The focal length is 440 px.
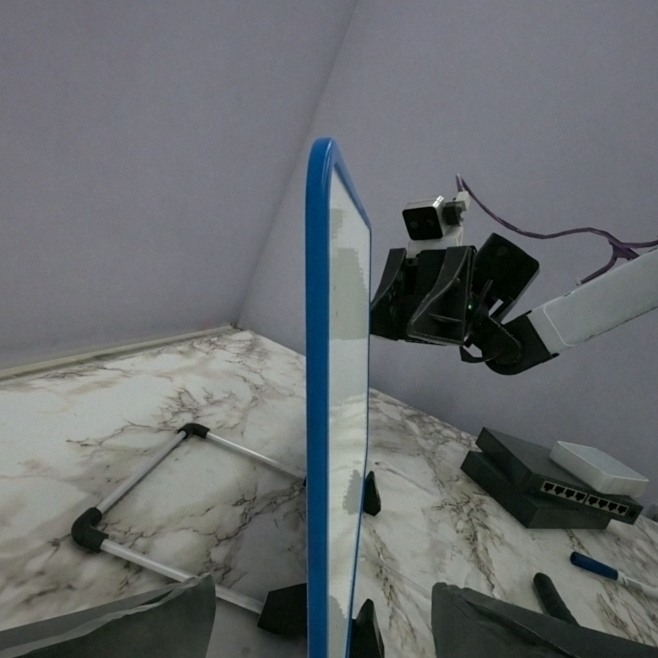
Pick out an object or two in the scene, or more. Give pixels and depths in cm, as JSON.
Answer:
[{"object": "whiteboard", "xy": [346, 337], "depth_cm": 17.0}, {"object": "small network switch", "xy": [598, 469], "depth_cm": 47.3}, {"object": "stand", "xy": [81, 531], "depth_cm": 22.3}, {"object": "marker", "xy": [653, 594], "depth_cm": 40.9}, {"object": "pliers", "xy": [544, 591], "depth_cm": 33.3}, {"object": "dark grey network switch", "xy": [528, 471], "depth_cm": 45.6}]

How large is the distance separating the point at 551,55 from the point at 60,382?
76.9cm

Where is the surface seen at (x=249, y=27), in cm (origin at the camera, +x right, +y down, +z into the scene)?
(-8.8, -33.7, 49.2)

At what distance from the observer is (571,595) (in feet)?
1.19

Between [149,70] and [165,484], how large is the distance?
35.2cm

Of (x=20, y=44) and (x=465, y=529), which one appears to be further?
(x=465, y=529)

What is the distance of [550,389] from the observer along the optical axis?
69.8 centimetres

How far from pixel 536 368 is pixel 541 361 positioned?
24.8 centimetres

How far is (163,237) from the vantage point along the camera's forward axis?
0.51 m

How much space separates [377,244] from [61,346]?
1.599ft

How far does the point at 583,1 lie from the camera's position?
636mm

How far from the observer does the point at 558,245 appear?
2.219 feet

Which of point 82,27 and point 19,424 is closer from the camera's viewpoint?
point 19,424

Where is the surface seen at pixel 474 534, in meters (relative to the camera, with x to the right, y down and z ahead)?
(0.131, 0.185, 0.395)

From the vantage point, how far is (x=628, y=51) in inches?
24.82

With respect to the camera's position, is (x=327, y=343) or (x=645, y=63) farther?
(x=645, y=63)

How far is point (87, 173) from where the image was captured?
1.237 ft

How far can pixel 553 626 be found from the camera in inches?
2.22
